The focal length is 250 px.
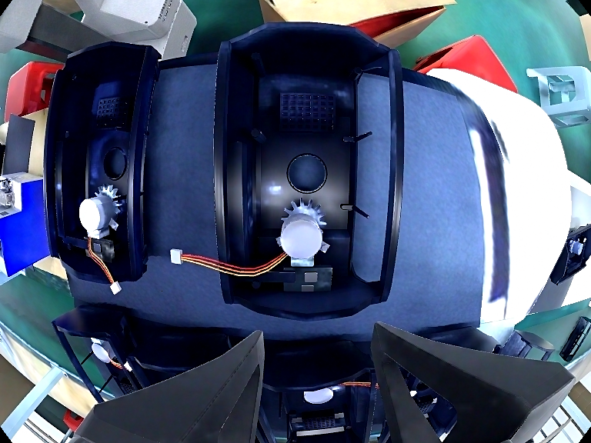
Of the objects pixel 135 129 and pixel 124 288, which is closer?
pixel 135 129

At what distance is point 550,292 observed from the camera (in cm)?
39.6

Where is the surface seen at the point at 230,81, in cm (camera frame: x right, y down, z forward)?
(-4.5, -9.6, 14.8)

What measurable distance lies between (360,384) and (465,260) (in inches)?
6.66

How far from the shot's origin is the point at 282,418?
10.77 inches

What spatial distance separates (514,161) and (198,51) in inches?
48.69

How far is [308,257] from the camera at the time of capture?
0.17 m

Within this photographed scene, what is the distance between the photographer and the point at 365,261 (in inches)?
8.70

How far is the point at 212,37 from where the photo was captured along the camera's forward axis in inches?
35.16

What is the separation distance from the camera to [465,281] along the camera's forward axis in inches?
9.02

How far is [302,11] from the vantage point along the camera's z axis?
60.9 centimetres

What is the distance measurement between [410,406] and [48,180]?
0.29 m

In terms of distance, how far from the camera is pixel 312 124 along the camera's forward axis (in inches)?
6.79

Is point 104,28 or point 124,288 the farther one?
point 104,28

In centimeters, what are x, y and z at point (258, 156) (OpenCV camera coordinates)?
(-2.9, -5.1, 18.9)

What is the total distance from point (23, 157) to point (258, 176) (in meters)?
0.63

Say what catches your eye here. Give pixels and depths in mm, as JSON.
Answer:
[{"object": "black fan housing", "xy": [88, 228], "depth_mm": 166}, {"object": "pale blue stool", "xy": [552, 112], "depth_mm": 777}, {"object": "dark grey mat", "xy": [23, 162], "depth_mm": 312}]

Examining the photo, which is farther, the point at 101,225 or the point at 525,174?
the point at 525,174
